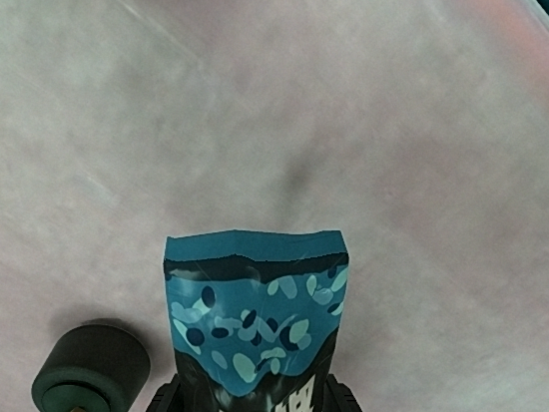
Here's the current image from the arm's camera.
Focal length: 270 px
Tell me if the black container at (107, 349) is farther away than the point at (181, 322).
yes
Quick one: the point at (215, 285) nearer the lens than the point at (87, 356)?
yes
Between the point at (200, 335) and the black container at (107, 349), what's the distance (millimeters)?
Taking depth into account, the point at (200, 335) and the black container at (107, 349) are 180 millimeters apart.
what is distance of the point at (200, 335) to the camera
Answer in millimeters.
The distance from the camera to the point at (200, 335) comes out to 122 millimeters.
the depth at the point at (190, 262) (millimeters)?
The point at (190, 262) is at a depth of 120 millimeters.
